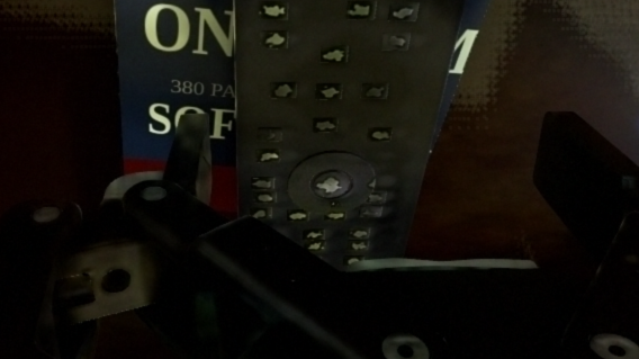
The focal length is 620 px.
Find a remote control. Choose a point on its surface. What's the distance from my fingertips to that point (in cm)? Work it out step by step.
Where the fingertips would meet: at (367, 127), depth ≈ 17.4 cm
Remote control: at (329, 26), depth ≈ 15.5 cm
Forward = object depth - fingertip depth = 15.5 - 17.4 = -1.9 cm
Right of the fingertips ≈ -1.3 cm
Down from the fingertips ≈ -2.5 cm
Total distance = √(forward² + right² + down²) = √((-1.9)² + (-1.3)² + (-2.5)²) = 3.4 cm
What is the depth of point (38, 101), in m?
0.236
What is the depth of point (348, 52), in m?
0.160
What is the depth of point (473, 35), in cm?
18.6
